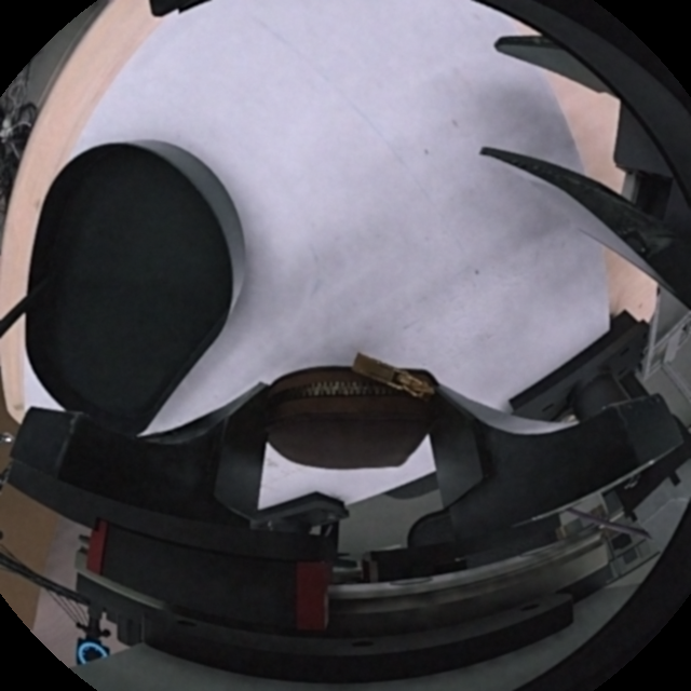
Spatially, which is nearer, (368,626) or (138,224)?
(368,626)

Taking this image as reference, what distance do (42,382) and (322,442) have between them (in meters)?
0.31

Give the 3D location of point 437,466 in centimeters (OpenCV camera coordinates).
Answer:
(4.2, 5.5, 12.1)

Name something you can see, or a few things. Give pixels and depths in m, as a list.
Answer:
- brown leather wallet [365,425]: 0.124 m

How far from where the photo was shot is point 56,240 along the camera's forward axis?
132 millimetres

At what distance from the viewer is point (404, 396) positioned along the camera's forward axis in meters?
0.12

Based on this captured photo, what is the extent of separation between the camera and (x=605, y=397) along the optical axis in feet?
0.65

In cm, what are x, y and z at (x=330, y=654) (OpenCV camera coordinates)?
(-0.1, 2.9, 1.6)

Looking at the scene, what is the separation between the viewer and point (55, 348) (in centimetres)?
19.1

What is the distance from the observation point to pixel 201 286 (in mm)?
175

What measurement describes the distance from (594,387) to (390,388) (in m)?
0.24

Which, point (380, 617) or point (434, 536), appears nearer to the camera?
point (380, 617)

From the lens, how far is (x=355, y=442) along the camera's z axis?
14.2 cm

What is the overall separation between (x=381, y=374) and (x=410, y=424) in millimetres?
27

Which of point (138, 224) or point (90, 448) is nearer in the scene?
point (90, 448)

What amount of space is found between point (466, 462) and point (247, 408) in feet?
0.28

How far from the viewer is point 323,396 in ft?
0.39

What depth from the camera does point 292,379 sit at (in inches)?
5.09
